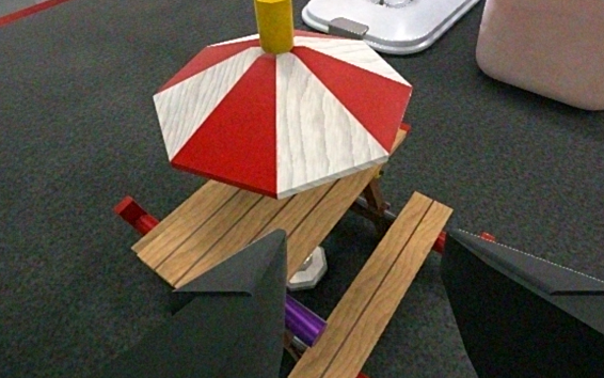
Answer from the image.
camera range to the bench seen at (375, 304) (cm) = 21.5
closer to camera (the white lid seen at (418, 10) vs the purple cylinder seen at (304, 318)) = purple cylinder
camera depth of the canopy seen at (249, 116) (cm) = 13.4
distance from point (259, 49) to the canopy seen at (249, 116) (cm) = 3.1
nearer of point (113, 48) and point (259, 49) = point (259, 49)
point (461, 154) vs point (247, 69) nearer = point (247, 69)
closest between point (428, 207) and point (161, 194) = point (428, 207)
measured distance the purple cylinder seen at (304, 318) to the bench seen at (375, 304) (cm) = 6.2
